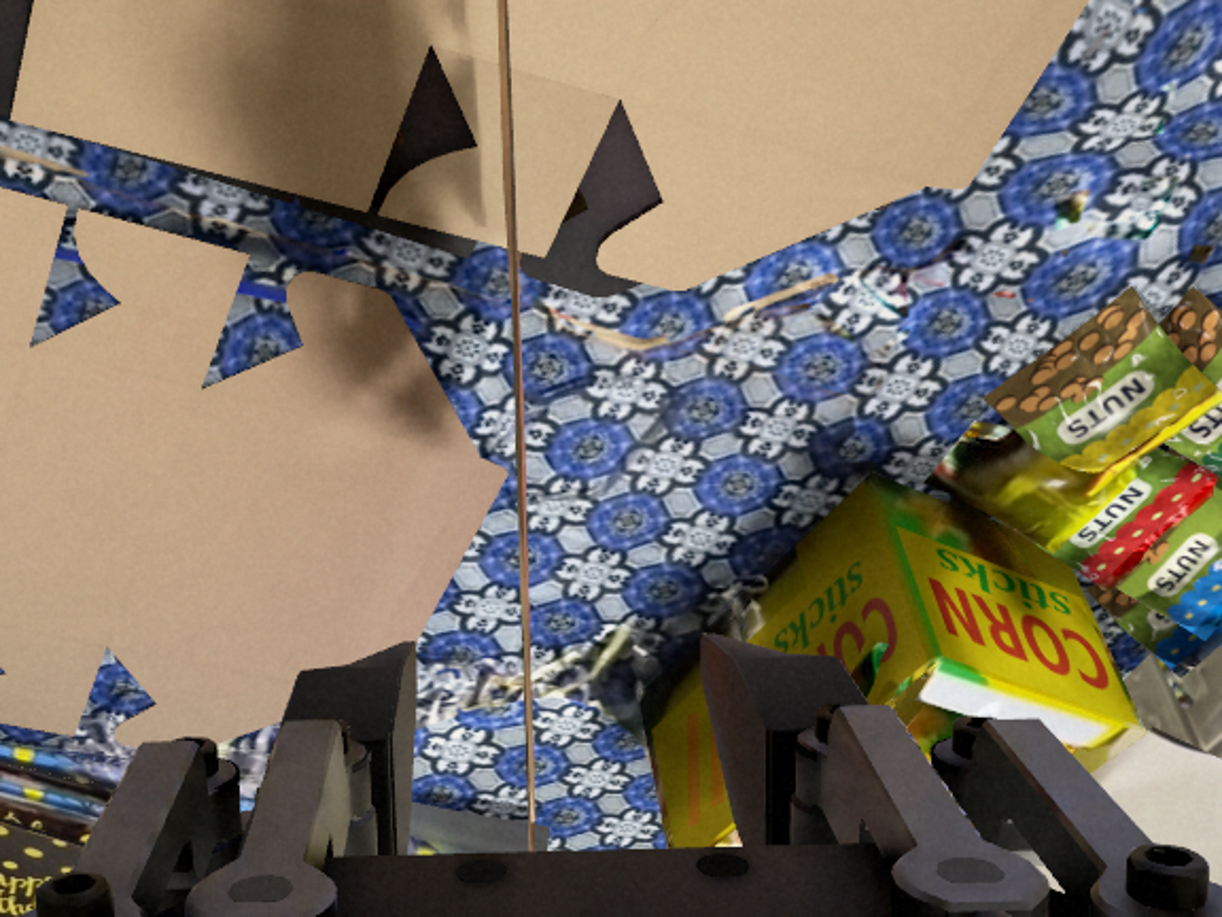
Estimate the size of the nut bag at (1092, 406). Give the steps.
Actual span ≈ 7.2 cm
Edge pixels: (1036, 449), (1175, 345)
Apparent span = √((1175 − 1036)² + (449 − 345)²) = 174 px
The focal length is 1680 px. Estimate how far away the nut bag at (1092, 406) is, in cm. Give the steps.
Depth = focal length × actual span ÷ apparent span = 1680 × 7.2 ÷ 174 = 69.5 cm
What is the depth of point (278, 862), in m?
0.128
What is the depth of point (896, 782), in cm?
13.9
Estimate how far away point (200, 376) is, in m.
0.701
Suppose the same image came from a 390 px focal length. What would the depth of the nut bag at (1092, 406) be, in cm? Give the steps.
Depth = focal length × actual span ÷ apparent span = 390 × 7.2 ÷ 174 = 16.1 cm
